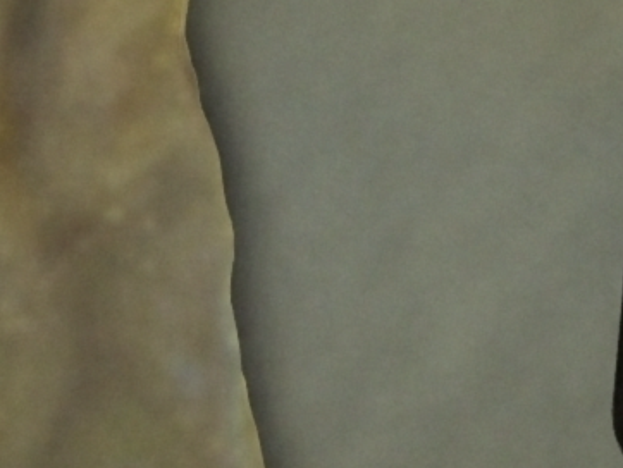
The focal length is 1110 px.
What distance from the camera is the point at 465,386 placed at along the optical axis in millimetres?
234

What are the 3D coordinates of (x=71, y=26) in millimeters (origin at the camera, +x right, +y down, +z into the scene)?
(-40, -35, 184)

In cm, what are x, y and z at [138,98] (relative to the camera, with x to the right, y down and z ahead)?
(-3.0, -2.4, 19.2)

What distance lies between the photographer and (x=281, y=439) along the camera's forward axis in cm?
23.3

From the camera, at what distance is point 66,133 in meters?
0.19

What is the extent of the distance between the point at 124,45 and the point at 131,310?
4.9cm

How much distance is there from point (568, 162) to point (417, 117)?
0.03 metres

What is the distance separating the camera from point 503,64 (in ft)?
0.71

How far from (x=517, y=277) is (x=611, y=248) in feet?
0.06

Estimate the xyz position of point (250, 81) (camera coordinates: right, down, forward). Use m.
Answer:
(-0.012, -0.029, 0.213)

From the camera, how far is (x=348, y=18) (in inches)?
8.34

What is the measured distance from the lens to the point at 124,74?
19.0cm

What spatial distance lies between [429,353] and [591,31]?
2.77 inches

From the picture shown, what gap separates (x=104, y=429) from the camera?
210 millimetres

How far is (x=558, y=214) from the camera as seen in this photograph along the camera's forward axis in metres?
0.23

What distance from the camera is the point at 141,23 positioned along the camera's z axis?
0.19 metres
